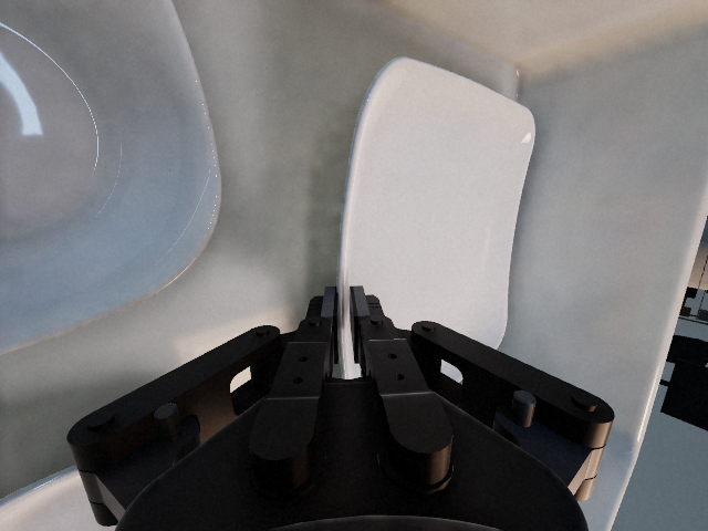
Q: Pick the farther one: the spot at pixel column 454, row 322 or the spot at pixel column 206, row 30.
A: The spot at pixel column 454, row 322
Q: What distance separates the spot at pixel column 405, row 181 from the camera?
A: ~188 mm
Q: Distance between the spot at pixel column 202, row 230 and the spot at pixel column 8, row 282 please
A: ~58 mm
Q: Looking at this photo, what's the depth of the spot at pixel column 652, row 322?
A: ~265 mm
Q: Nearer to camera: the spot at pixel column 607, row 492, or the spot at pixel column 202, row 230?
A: The spot at pixel column 202, row 230
